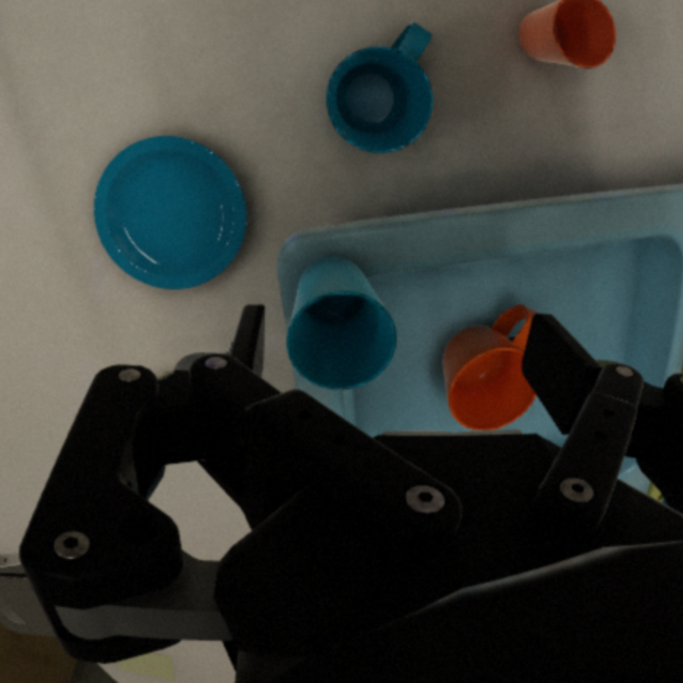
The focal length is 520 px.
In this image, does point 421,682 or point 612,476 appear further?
point 612,476

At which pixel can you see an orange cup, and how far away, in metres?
(575, 15), 0.240 metres

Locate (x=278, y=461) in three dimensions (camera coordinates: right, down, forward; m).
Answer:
(-0.011, 0.023, 0.096)

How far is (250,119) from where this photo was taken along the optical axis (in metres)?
0.282

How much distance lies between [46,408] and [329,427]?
1.203 feet

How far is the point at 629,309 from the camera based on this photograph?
316 millimetres

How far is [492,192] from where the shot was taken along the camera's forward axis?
31.5 centimetres

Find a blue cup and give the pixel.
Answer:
(332, 351)

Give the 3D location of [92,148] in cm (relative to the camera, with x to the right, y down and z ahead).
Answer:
(-15.3, -11.7, 28.0)

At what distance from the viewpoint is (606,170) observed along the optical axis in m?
0.313

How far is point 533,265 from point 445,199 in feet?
0.225

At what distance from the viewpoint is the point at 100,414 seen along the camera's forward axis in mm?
91

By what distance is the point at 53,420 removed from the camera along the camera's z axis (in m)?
0.375

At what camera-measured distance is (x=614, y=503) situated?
8.2 cm

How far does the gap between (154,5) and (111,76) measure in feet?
0.168

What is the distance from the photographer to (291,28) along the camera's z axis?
10.18 inches

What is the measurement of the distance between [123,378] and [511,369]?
0.858ft

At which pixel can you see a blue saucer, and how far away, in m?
(155, 225), 0.304 m

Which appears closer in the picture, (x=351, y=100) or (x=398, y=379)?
(x=351, y=100)

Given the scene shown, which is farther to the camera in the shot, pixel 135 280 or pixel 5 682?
pixel 5 682
